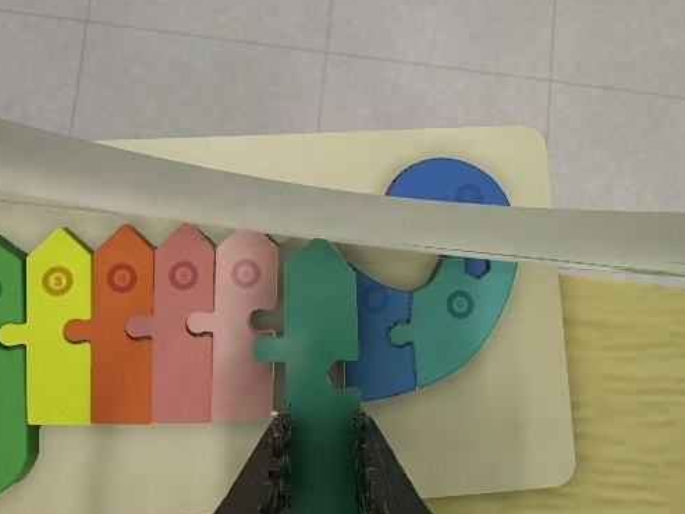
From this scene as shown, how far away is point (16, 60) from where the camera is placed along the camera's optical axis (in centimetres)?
79.2

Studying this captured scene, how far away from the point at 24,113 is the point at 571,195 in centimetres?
139.7

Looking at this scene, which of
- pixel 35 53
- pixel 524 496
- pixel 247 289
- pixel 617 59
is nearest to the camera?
pixel 247 289

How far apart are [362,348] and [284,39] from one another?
96.0 centimetres

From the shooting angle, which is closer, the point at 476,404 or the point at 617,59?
the point at 476,404

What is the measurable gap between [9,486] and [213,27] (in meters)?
1.011

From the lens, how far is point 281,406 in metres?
0.131

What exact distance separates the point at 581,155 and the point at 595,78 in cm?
21.6

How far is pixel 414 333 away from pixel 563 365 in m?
0.060

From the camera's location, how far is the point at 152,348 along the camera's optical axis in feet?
0.393

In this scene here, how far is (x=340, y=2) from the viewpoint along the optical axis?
2.893ft

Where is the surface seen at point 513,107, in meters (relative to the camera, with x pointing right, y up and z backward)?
(0.447, 0.396, -0.931)

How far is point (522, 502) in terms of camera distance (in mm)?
144

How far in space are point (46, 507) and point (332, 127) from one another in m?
0.869

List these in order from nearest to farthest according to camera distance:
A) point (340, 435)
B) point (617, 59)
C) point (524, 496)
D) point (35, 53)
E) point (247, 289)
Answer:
point (340, 435) < point (247, 289) < point (524, 496) < point (35, 53) < point (617, 59)

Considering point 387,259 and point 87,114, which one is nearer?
point 387,259

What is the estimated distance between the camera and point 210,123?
84.4 cm

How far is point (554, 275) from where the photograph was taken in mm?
139

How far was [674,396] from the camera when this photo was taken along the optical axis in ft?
0.496

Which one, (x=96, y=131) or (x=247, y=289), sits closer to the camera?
(x=247, y=289)

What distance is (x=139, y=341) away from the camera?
119mm

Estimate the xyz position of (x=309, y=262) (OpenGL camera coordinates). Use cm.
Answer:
(-1.1, -0.1, -10.8)

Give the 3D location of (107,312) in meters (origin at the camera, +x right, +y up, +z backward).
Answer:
(-0.082, -0.019, -0.118)
